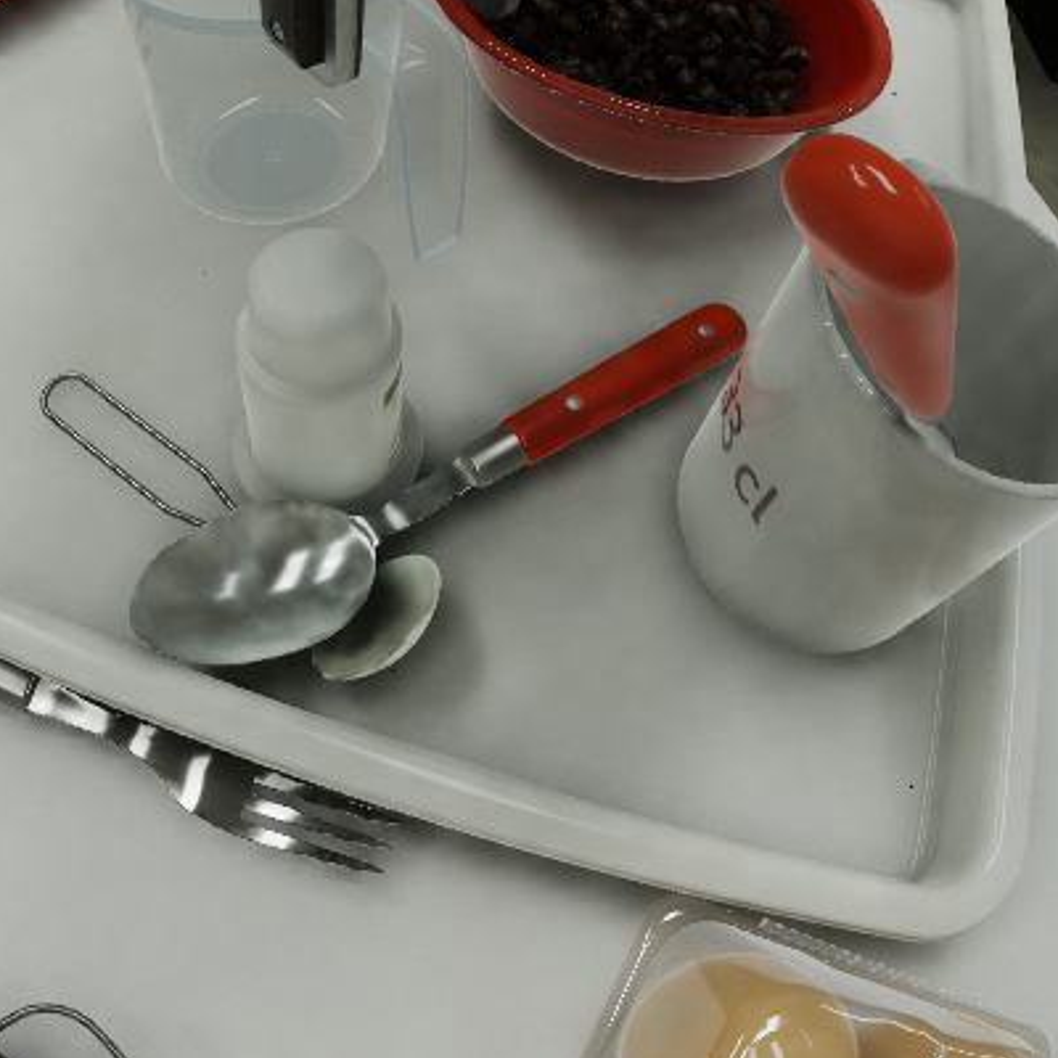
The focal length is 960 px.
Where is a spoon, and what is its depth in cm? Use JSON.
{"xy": [273, 572], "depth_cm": 22.4}
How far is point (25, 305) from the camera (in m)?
0.248
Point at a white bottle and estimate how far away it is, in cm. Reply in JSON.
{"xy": [339, 398], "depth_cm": 19.6}
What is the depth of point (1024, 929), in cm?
22.8
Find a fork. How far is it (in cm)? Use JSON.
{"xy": [202, 781], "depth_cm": 20.6}
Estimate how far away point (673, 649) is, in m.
0.241
